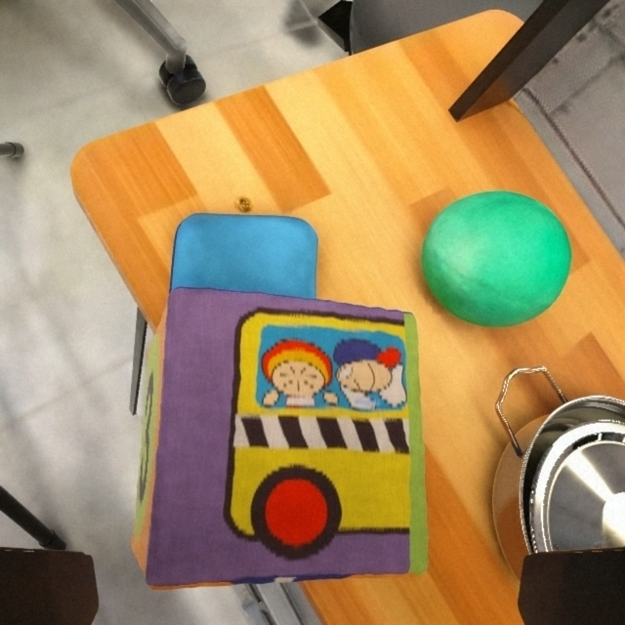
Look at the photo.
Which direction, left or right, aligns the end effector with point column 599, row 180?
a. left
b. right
b
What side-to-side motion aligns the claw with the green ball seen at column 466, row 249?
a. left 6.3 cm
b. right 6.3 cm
b
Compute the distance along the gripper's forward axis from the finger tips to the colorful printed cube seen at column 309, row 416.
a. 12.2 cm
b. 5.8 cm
b
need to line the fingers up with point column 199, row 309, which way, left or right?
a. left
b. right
a
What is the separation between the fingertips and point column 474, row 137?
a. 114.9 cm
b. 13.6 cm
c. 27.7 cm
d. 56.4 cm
c
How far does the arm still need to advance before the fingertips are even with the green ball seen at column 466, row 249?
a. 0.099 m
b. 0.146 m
b
